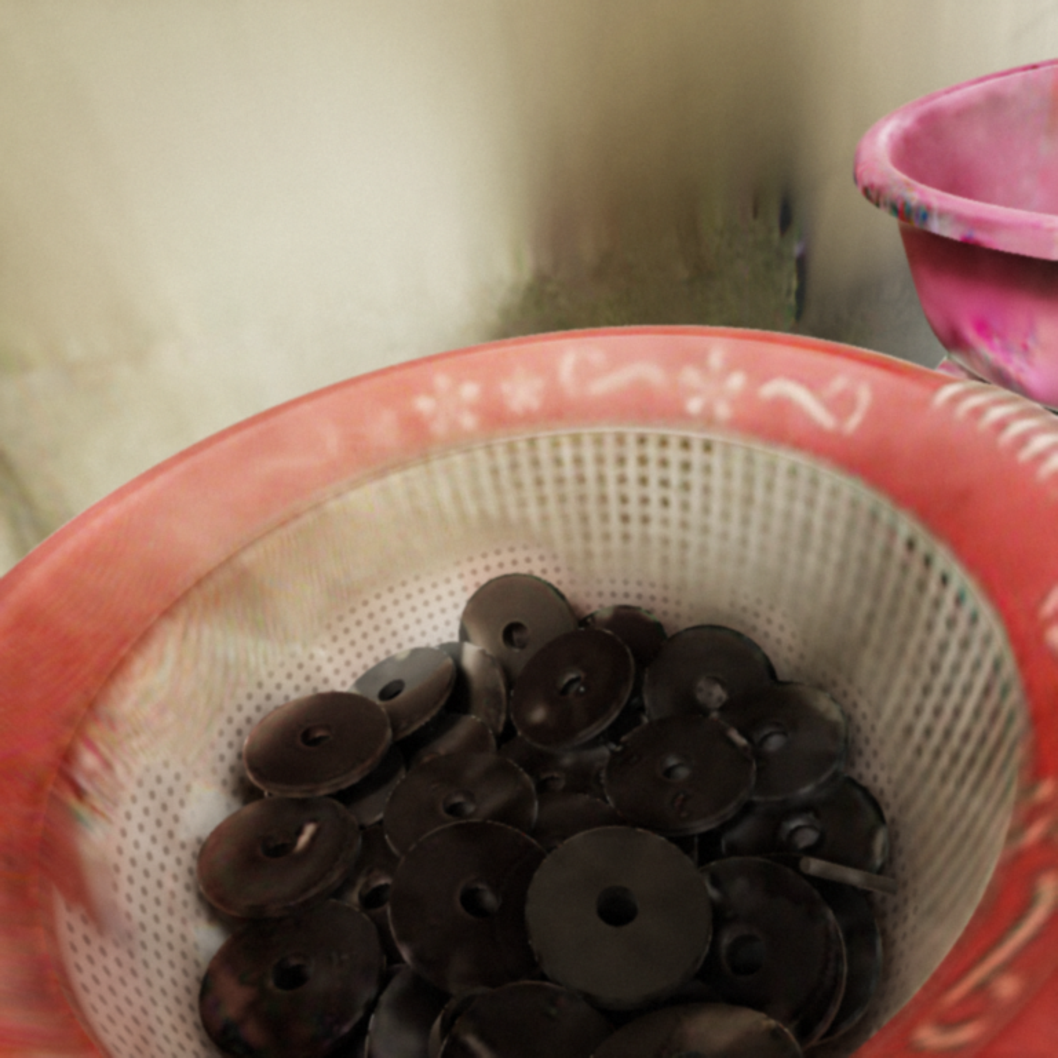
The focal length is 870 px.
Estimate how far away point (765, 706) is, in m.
0.189
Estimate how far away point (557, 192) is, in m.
0.473
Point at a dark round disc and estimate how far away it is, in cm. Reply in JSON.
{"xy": [312, 728], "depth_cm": 18.9}
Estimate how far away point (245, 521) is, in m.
0.193
